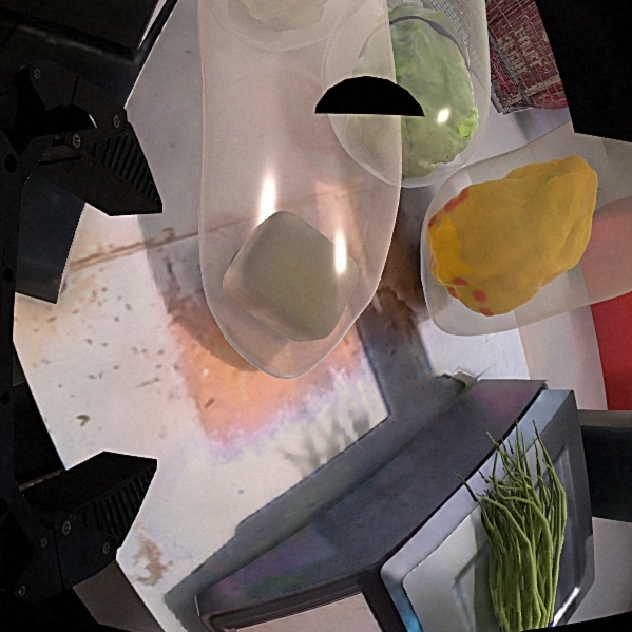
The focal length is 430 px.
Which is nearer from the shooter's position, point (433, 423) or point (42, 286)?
point (42, 286)

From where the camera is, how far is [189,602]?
1.095ft

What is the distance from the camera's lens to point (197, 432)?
1.180 ft

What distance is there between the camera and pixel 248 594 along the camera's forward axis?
314 mm

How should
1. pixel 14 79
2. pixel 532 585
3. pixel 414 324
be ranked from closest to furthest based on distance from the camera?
1. pixel 14 79
2. pixel 532 585
3. pixel 414 324

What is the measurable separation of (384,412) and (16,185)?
45.0 cm

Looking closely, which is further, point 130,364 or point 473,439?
point 473,439

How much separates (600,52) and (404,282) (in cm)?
50.4

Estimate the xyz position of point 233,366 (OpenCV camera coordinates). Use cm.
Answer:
(-7.4, 4.6, 38.4)

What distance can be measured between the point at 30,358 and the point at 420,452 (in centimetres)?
39.6

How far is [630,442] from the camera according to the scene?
1.400 feet

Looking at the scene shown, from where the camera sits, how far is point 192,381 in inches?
14.23

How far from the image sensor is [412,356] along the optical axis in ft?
1.661

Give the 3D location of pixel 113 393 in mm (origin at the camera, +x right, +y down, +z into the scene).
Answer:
(-165, 66, 323)

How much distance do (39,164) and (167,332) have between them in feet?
0.823

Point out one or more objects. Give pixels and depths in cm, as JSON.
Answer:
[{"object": "shopping trolley", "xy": [509, 70], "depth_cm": 144.0}]

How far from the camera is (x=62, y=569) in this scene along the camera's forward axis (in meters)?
0.098

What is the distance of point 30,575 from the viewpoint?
83 millimetres
